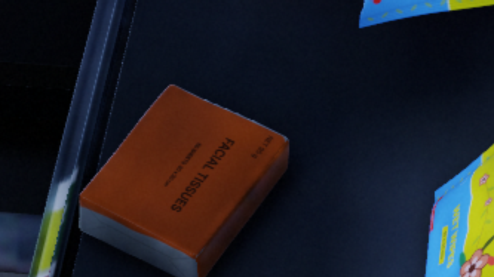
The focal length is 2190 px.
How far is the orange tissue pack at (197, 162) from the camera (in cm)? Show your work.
Actual size ≈ 11.5 cm
Endpoints: (129, 253), (235, 112)
Apparent size = √((235 - 129)² + (253 - 112)²) = 176 px
Depth = focal length · actual size / apparent size = 2190 · 11.5 / 176 = 143.1 cm
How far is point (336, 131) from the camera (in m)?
1.42
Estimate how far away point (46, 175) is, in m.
2.49
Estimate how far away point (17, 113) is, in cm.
257.1
